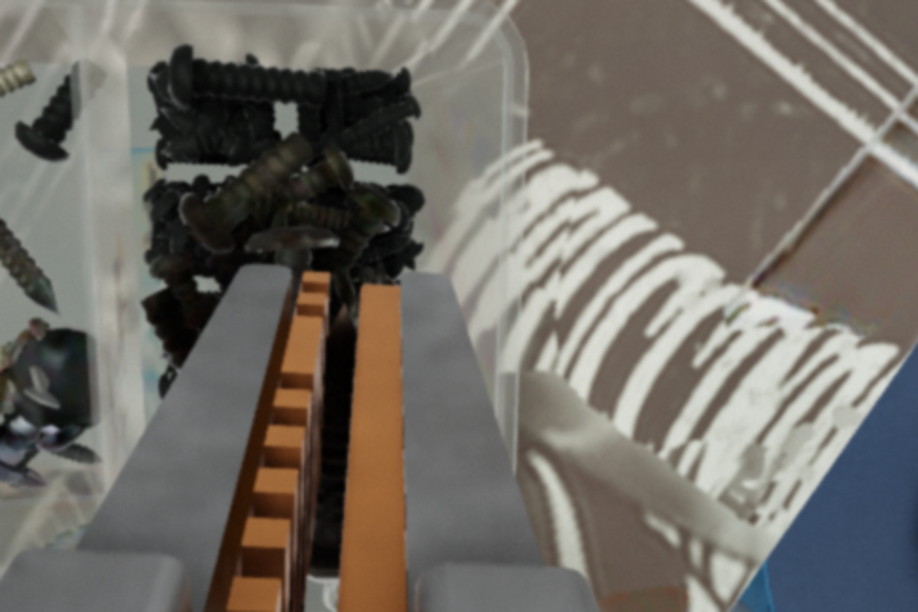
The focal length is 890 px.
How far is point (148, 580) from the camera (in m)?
0.031
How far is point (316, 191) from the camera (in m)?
0.108
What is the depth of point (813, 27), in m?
0.133
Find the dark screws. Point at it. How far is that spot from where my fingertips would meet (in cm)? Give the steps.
Where the fingertips would meet: pixel (342, 358), depth ≈ 7.3 cm
Dark screws: pixel (350, 112), depth ≈ 10.9 cm
Ahead = object depth - fingertip depth = 10.9 - 7.3 = 3.6 cm
Right of the fingertips ≈ -0.1 cm
Down from the fingertips ≈ -2.9 cm
Straight-line distance = √(ahead² + right² + down²) = √(3.6² + (-0.1)² + (-2.9)²) = 4.6 cm
